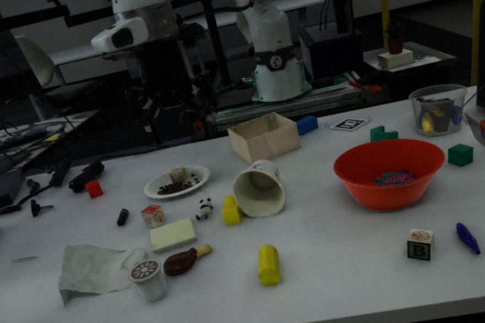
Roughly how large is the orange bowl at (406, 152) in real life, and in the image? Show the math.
Actual size ≈ 15.6 cm
Edge pixels: (336, 174), (434, 174)
Apparent size = 434 − 336 = 98 px
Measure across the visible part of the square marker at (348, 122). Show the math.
Actual size ≈ 11.8 cm
Edge pixels: (324, 126), (372, 120)
Apparent size = √((372 − 324)² + (126 − 120)²) = 48 px
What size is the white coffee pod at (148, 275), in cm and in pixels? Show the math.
Actual size ≈ 6.2 cm
Edge pixels: (138, 263), (165, 296)
Apparent size = √((165 − 138)² + (296 − 263)²) = 43 px
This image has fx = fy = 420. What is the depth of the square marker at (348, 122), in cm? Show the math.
Depth = focal length × actual size ÷ apparent size = 420 × 11.8 ÷ 48 = 103.2 cm
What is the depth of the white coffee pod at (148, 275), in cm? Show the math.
Depth = focal length × actual size ÷ apparent size = 420 × 6.2 ÷ 43 = 60.6 cm
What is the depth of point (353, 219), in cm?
68.6
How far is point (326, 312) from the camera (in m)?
0.52
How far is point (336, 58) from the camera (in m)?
1.40
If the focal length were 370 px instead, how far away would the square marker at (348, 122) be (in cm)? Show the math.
Depth = focal length × actual size ÷ apparent size = 370 × 11.8 ÷ 48 = 91.0 cm
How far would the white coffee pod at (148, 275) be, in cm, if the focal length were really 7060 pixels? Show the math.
Depth = focal length × actual size ÷ apparent size = 7060 × 6.2 ÷ 43 = 1018.0 cm
